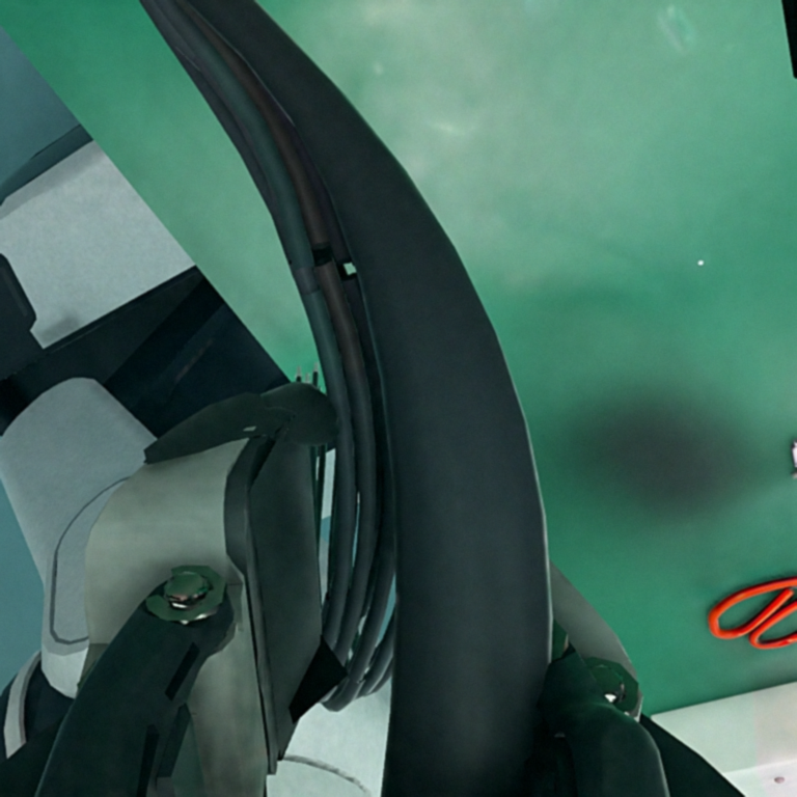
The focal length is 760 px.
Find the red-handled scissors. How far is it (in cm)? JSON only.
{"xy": [769, 617], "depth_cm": 57.5}
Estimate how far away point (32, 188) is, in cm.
83.9
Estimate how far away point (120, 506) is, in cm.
9.4
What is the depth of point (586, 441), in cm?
46.7
